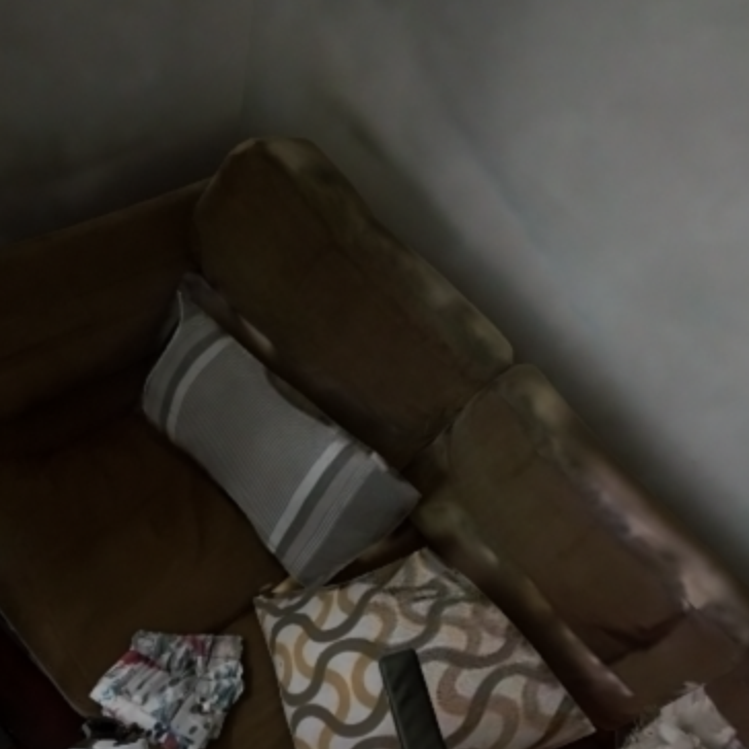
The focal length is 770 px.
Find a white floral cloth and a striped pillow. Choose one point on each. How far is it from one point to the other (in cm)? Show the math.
White floral cloth: at (198, 688), depth ≈ 137.9 cm
Striped pillow: at (262, 439), depth ≈ 148.9 cm
Difference across the image ≈ 45.1 cm
Depth difference = 148.9 - 137.9 = 11.0 cm
Straight-line distance = √(difference across the image² + depth difference²) = √(45.1² + 11.0²) = 46.4 cm
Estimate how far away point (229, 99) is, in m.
2.008
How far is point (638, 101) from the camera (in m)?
1.323
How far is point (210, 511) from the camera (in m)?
1.583
